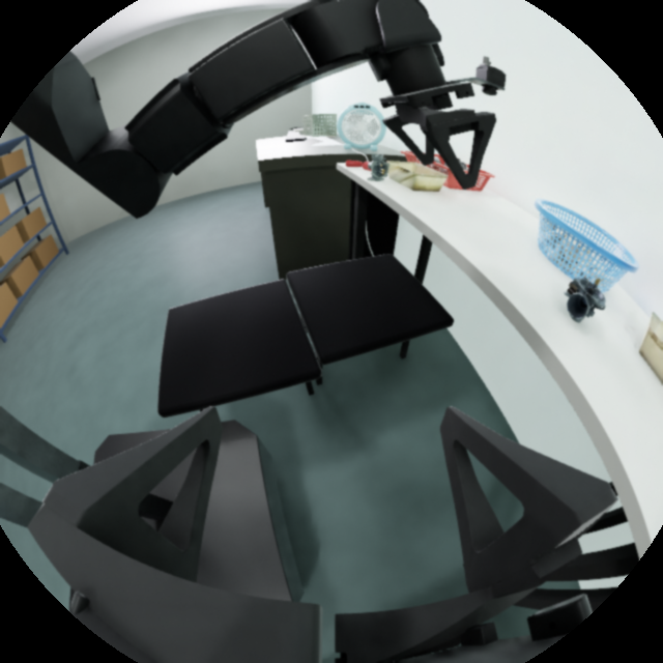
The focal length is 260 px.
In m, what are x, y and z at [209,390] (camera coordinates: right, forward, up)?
(-0.297, 0.588, -0.143)

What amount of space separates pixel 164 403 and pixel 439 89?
0.755 m

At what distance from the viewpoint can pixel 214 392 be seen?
58.5 cm

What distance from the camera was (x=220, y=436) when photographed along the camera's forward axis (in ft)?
0.344

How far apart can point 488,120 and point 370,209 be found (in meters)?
1.390

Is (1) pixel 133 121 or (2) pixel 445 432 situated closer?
(2) pixel 445 432

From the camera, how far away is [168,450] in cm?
6.6

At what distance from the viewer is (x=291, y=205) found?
125.6cm

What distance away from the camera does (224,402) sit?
58.6cm

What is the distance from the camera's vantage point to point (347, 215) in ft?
4.481

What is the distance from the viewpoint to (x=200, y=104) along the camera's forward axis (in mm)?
155

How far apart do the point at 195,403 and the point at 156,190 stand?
49.6cm

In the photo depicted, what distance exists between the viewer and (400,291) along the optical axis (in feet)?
2.776

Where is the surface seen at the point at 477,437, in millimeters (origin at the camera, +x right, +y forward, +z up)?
(50, 76, -37)

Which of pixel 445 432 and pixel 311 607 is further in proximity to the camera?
pixel 445 432

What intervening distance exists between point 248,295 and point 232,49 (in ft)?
2.459

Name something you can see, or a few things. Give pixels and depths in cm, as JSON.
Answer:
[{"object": "black stool", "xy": [386, 297], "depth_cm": 82.3}, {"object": "blue plastic basket", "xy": [617, 260], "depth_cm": 25.1}, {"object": "light blue desk fan", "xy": [356, 135], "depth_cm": 115.2}]

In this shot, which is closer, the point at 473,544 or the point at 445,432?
the point at 473,544
